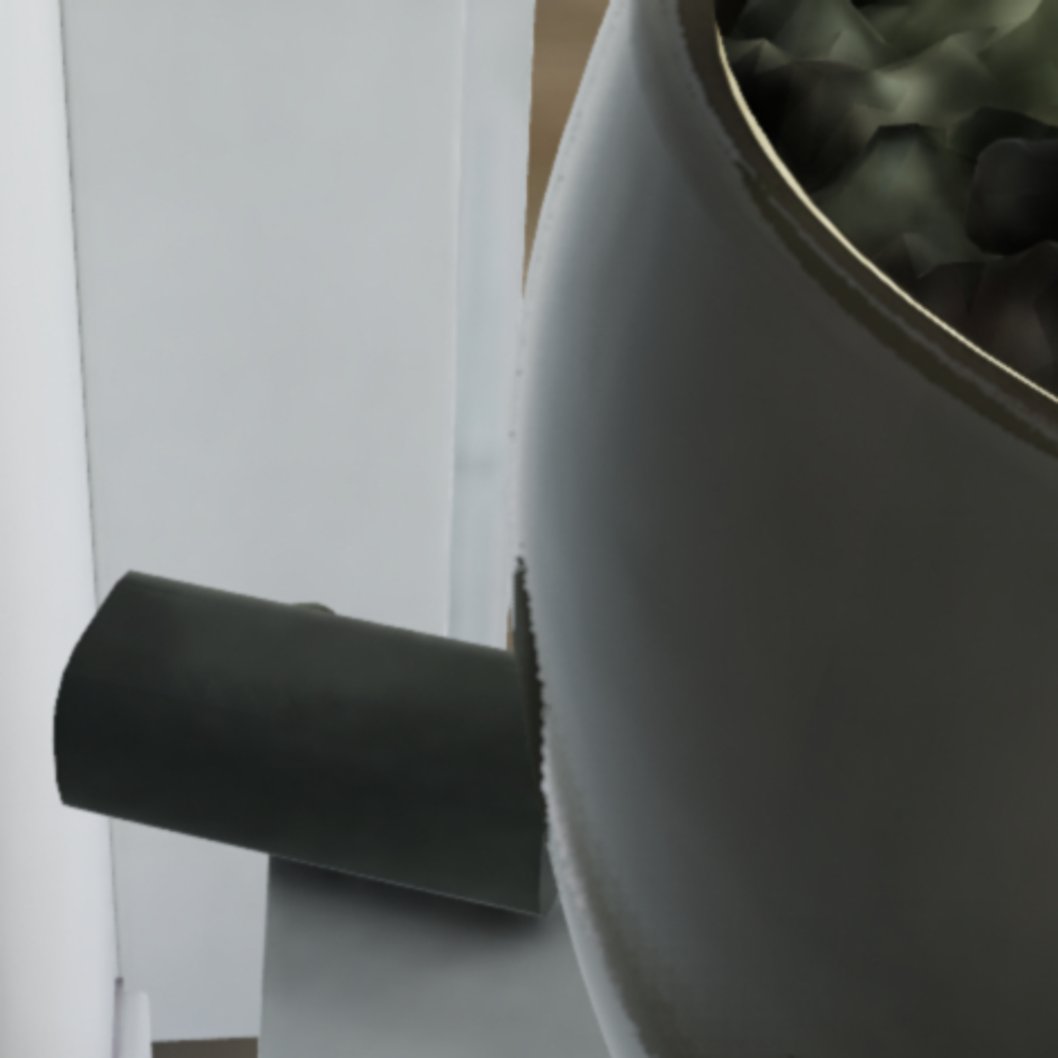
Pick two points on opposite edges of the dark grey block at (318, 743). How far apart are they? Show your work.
Real size ≈ 4.3 cm
Endpoints: (291, 860), (349, 616)
Apparent size = √((349 − 291)² + (860 − 616)²) = 251 px
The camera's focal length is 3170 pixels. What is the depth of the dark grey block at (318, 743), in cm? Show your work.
Distance = focal length × real size ÷ apparent size = 3170 × 4.3 ÷ 251 = 54.3 cm
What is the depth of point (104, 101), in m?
0.947
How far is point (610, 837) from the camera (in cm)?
32.2
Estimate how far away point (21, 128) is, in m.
0.787
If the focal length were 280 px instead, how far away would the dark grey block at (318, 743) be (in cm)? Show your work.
Distance = focal length × real size ÷ apparent size = 280 × 4.3 ÷ 251 = 4.8 cm
